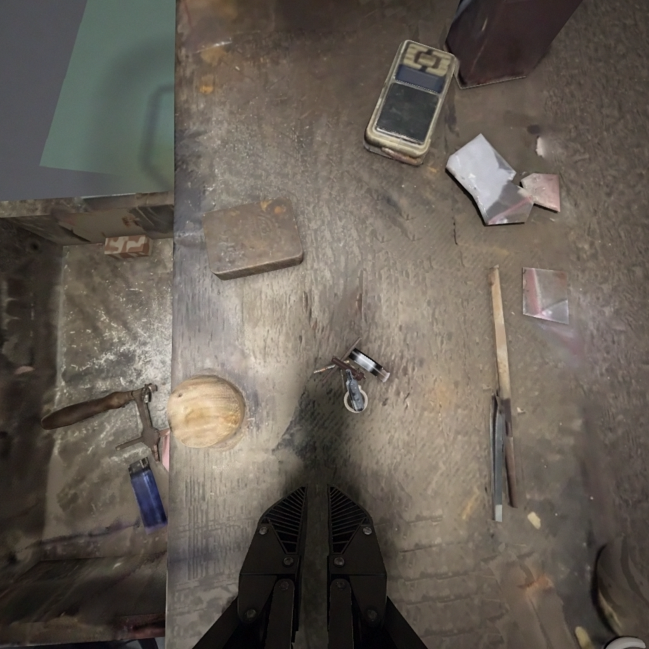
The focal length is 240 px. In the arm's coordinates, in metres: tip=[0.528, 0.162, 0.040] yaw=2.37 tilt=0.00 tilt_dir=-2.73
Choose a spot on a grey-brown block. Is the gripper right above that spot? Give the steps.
Grey-brown block: at (229, 254)
Spot straight below the gripper: (325, 469)
Offset right in the picture ≈ -0.089 m
Offset up in the picture ≈ 0.193 m
Picture right, in the arm's axes = (cos(yaw), sin(yaw)) = (cos(2.37), sin(2.37)) = (-0.717, 0.697)
Picture up, in the arm's axes = (-sin(yaw), cos(yaw)) = (-0.697, -0.717)
Move = offset right · picture right + offset up · picture up = -0.089 · (-0.717, 0.697) + 0.193 · (-0.697, -0.717) = (-0.071, -0.200) m
Target = tip + move = (0.528, 0.162) + (-0.071, -0.200) = (0.457, -0.038) m
Length of the move = √((-0.071)² + (-0.200)²) = 0.212 m
Lined up (within 0.02 m)? 0.212 ≥ 0.02, so no
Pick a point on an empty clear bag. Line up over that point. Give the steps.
Empty clear bag: at (550, 303)
Spot straight below the gripper: (325, 469)
Offset right in the picture ≈ 0.217 m
Offset up in the picture ≈ 0.151 m
Picture right, in the arm's axes = (cos(yaw), sin(yaw)) = (cos(2.37), sin(2.37)) = (-0.717, 0.697)
Picture up, in the arm's axes = (-sin(yaw), cos(yaw)) = (-0.697, -0.717)
Move = offset right · picture right + offset up · picture up = 0.217 · (-0.717, 0.697) + 0.151 · (-0.697, -0.717) = (-0.261, 0.043) m
Target = tip + move = (0.528, 0.162) + (-0.261, 0.043) = (0.267, 0.205) m
Length of the move = √((-0.261)² + 0.043²) = 0.265 m
Already lined up (within 0.02 m)? 0.265 ≥ 0.02, so no
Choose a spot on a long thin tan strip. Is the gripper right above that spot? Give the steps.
Long thin tan strip: at (498, 319)
Spot straight below the gripper: (325, 469)
Offset right in the picture ≈ 0.164 m
Offset up in the picture ≈ 0.136 m
Picture right, in the arm's axes = (cos(yaw), sin(yaw)) = (cos(2.37), sin(2.37)) = (-0.717, 0.697)
Picture up, in the arm's axes = (-sin(yaw), cos(yaw)) = (-0.697, -0.717)
Move = offset right · picture right + offset up · picture up = 0.164 · (-0.717, 0.697) + 0.136 · (-0.697, -0.717) = (-0.212, 0.017) m
Target = tip + move = (0.528, 0.162) + (-0.212, 0.017) = (0.316, 0.179) m
Length of the move = √((-0.212)² + 0.017²) = 0.213 m
Lined up (within 0.02 m)? 0.213 ≥ 0.02, so no
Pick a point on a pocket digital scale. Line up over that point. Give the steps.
Pocket digital scale: at (419, 106)
Spot straight below the gripper: (325, 469)
Offset right in the picture ≈ 0.092 m
Offset up in the picture ≈ 0.345 m
Picture right, in the arm's axes = (cos(yaw), sin(yaw)) = (cos(2.37), sin(2.37)) = (-0.717, 0.697)
Picture up, in the arm's axes = (-sin(yaw), cos(yaw)) = (-0.697, -0.717)
Move = offset right · picture right + offset up · picture up = 0.092 · (-0.717, 0.697) + 0.345 · (-0.697, -0.717) = (-0.306, -0.183) m
Target = tip + move = (0.528, 0.162) + (-0.306, -0.183) = (0.222, -0.021) m
Length of the move = √((-0.306)² + (-0.183)²) = 0.357 m
Already lined up (within 0.02 m)? 0.357 ≥ 0.02, so no
